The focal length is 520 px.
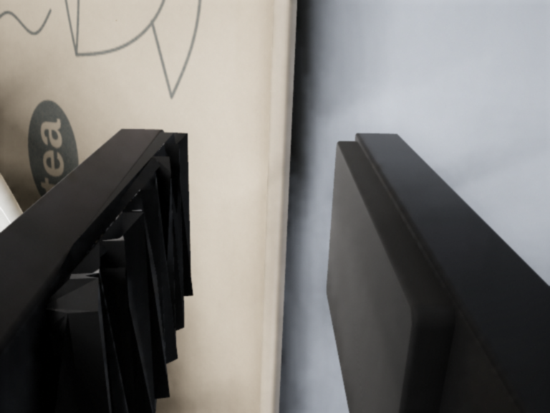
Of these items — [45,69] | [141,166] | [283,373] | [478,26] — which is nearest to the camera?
[141,166]

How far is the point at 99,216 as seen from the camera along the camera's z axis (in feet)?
0.154

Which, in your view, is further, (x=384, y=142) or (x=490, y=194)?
(x=490, y=194)

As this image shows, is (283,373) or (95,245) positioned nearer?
(95,245)

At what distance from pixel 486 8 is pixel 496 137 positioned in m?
0.023

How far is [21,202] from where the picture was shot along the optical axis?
171mm

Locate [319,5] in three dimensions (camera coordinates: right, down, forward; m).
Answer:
(0.009, -0.042, 0.108)

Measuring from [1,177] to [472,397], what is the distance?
0.109 m

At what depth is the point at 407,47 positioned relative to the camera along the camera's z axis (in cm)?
10.0

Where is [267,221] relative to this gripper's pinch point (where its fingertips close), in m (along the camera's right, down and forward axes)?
(0.001, 0.001, 0.022)

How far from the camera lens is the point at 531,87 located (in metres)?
0.091

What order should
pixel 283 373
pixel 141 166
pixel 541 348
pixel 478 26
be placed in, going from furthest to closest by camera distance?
pixel 283 373 → pixel 478 26 → pixel 141 166 → pixel 541 348

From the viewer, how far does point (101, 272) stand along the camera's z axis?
0.042 metres

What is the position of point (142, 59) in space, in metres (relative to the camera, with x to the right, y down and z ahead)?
(-0.034, -0.037, 0.132)

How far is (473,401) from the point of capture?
0.034 m

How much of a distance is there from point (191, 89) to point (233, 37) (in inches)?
0.67

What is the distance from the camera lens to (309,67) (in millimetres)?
112

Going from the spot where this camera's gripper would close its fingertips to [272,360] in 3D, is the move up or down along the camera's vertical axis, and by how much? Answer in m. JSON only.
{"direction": "down", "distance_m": 0.031}

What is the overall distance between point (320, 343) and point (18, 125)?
0.383ft

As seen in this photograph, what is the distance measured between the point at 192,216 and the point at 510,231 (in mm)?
75

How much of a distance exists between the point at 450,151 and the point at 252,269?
5.3 cm

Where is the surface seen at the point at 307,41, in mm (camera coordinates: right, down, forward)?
(7, -35, 111)

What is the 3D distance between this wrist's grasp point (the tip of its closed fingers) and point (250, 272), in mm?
45

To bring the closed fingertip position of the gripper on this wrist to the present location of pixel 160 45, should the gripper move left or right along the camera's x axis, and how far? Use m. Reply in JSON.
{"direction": "left", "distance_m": 0.026}

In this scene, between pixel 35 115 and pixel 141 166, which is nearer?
pixel 141 166

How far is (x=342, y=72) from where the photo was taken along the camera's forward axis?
0.108 m

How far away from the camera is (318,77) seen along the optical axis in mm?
111
